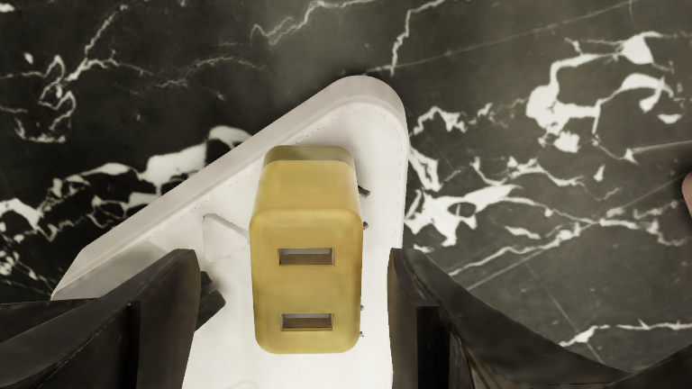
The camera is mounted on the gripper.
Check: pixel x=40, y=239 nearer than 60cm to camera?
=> yes
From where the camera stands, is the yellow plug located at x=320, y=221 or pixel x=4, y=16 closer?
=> The yellow plug located at x=320, y=221 is nearer the lens.
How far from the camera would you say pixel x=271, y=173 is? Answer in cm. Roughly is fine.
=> Pixel x=271, y=173 sits about 15cm away.
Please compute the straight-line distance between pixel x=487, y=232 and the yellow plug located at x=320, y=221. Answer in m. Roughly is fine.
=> roughly 0.10m
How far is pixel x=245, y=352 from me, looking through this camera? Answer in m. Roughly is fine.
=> Somewhere near 0.21m.
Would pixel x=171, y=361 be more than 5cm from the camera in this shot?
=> yes
